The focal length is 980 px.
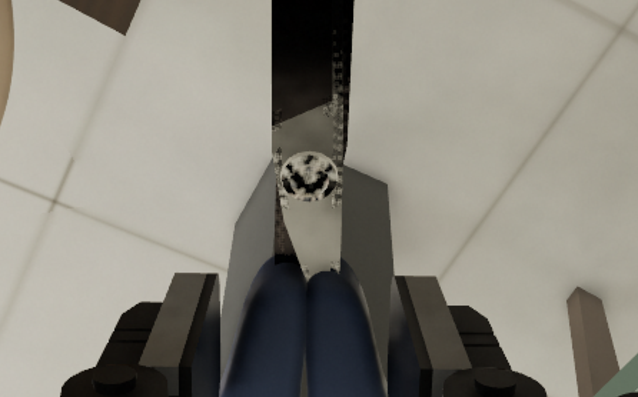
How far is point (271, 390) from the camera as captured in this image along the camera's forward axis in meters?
0.16

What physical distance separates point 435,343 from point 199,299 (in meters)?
0.04

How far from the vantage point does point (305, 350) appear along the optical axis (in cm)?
15.8

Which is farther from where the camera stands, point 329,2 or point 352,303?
point 352,303

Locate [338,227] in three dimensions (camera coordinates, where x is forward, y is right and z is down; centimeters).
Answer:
(14.6, 0.3, 0.4)

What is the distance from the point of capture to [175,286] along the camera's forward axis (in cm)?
14.7

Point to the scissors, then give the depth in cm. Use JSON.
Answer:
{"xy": [281, 302], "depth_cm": 15.0}

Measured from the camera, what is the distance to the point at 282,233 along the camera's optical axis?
0.489 feet

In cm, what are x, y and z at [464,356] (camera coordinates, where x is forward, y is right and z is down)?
(12.5, 1.9, 2.0)

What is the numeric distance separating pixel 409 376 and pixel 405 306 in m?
0.01

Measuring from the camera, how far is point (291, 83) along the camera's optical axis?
0.436 feet

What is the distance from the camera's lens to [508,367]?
5.16 inches

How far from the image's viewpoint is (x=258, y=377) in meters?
0.16

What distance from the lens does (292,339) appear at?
15.4 centimetres

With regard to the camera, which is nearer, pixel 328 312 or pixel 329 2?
pixel 329 2

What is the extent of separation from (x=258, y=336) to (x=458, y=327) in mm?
32

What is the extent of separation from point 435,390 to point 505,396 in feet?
0.04
